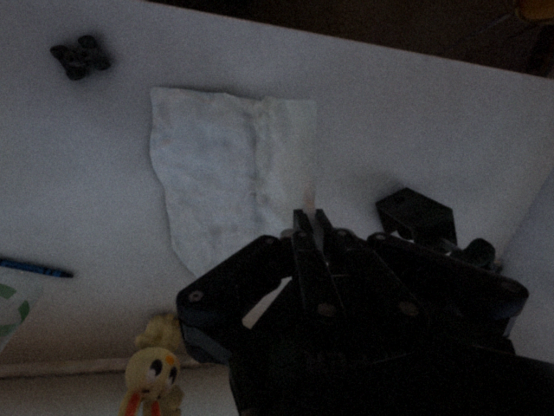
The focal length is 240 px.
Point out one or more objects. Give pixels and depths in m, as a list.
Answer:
- small black wheeled toy [83,55]: 0.193 m
- yellow bunny toy [151,385]: 0.247 m
- blue crayon [10,264]: 0.255 m
- orange-yellow chair [525,12]: 0.640 m

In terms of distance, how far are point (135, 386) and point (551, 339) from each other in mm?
534

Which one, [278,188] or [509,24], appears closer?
[278,188]

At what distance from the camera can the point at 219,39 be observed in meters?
0.217

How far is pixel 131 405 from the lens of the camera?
231mm

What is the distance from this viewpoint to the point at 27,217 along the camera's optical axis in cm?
24.5

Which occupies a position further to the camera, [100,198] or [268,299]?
[268,299]

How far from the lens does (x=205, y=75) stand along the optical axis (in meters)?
0.226

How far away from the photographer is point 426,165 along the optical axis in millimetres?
311

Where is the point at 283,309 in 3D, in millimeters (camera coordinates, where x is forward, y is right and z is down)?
(83, 2, 35)

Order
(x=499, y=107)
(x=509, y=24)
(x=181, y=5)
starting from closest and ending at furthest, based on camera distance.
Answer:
(x=499, y=107) → (x=181, y=5) → (x=509, y=24)

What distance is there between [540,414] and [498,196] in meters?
0.430

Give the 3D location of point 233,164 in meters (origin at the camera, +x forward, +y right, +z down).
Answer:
(0.252, -0.048, -0.047)

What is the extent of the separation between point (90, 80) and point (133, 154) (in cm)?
7.2

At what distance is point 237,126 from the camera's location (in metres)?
0.231

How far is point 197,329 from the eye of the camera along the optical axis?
0.081 m

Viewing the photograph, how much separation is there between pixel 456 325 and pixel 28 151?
34.7 centimetres

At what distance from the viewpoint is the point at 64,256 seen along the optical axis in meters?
0.271
